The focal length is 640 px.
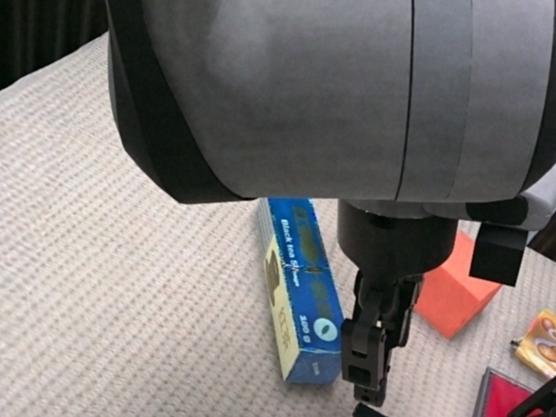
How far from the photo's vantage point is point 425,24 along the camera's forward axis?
0.21 metres

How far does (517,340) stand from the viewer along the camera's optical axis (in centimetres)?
65.7

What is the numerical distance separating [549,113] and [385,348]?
0.24m

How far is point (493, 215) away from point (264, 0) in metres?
0.18

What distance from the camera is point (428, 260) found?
37.5cm

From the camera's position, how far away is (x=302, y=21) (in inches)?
8.43

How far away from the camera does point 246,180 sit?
0.24m

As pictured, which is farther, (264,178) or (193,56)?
(264,178)

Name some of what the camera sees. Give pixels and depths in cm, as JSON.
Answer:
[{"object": "long blue box", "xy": [299, 293], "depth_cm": 57.1}]

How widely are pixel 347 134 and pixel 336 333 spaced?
0.36 m

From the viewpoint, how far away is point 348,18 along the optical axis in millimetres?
213

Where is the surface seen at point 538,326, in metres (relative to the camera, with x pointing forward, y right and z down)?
(0.674, 0.280, 0.127)

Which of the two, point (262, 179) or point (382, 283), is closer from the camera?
point (262, 179)

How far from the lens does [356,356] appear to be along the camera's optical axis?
0.39 m

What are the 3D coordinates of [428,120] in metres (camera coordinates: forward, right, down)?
(0.215, 0.050, -0.029)

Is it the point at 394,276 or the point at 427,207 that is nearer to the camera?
the point at 427,207

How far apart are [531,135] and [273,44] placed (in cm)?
9.2

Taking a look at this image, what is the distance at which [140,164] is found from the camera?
9.62 inches
